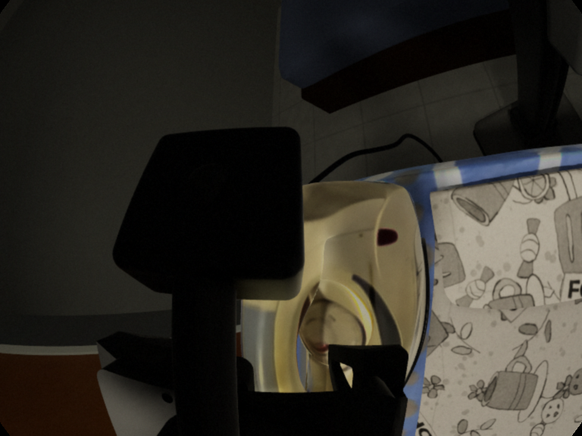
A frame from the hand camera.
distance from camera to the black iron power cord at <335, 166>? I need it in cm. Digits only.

23.5

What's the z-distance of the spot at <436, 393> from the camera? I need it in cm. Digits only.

15.1

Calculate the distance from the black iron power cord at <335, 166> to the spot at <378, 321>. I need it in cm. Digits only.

14.9

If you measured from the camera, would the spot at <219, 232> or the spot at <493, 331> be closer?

spot at <219, 232>

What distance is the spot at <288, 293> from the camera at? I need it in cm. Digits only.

5.1

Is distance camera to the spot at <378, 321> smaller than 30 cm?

Yes

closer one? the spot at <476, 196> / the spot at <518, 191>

spot at <518, 191>

